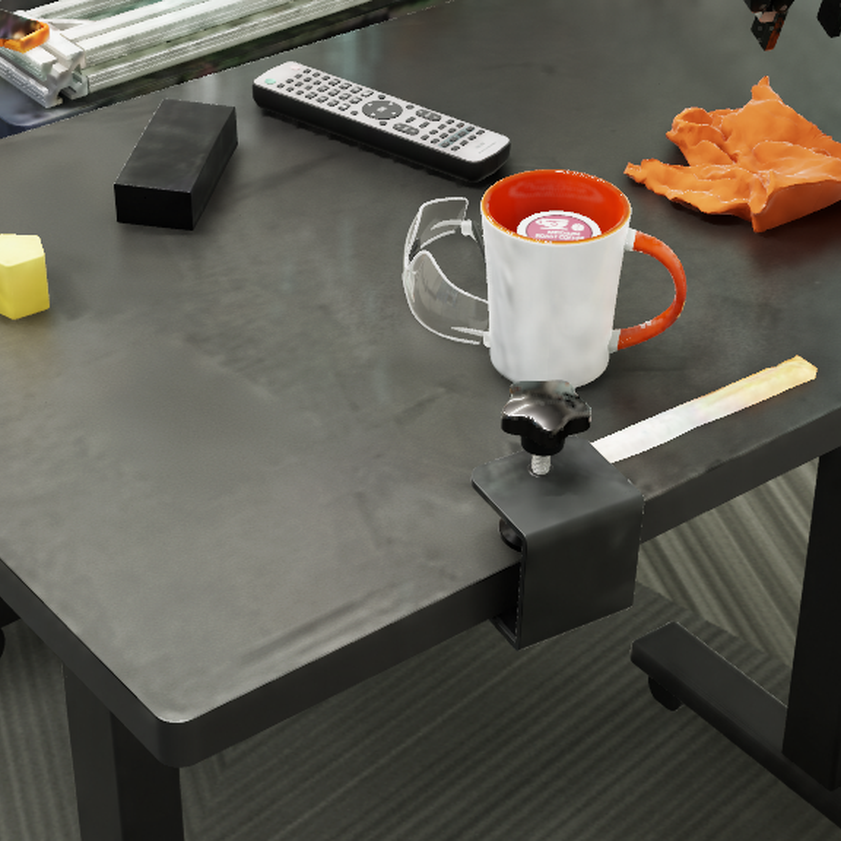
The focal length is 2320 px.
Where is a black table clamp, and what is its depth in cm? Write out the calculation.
Position in the image: (575, 527)
Edges: (543, 381), (574, 629)
Apparent size = sqrt((574 - 543)^2 + (629 - 381)^2) = 250 px
Real size ≈ 14.3 cm
Distance from the camera = focal length * real size / apparent size = 2320 * 14.3 / 250 = 132.7 cm
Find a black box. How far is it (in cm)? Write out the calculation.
Position in the image: (184, 170)
Edges: (136, 144), (216, 185)
Apparent size = sqrt((216 - 136)^2 + (185 - 144)^2) = 90 px
Real size ≈ 6.1 cm
Distance from the camera = focal length * real size / apparent size = 2320 * 6.1 / 90 = 157.2 cm
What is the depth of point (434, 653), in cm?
247.5
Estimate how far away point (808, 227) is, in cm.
160.3
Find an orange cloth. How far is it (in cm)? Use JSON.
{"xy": [777, 158], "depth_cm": 163.6}
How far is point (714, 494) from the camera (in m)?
1.38
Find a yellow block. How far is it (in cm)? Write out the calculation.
Position in the image: (12, 281)
Edges: (9, 235), (19, 318)
Apparent size = sqrt((19 - 9)^2 + (318 - 235)^2) = 84 px
Real size ≈ 5.3 cm
Distance from the camera = focal length * real size / apparent size = 2320 * 5.3 / 84 = 146.4 cm
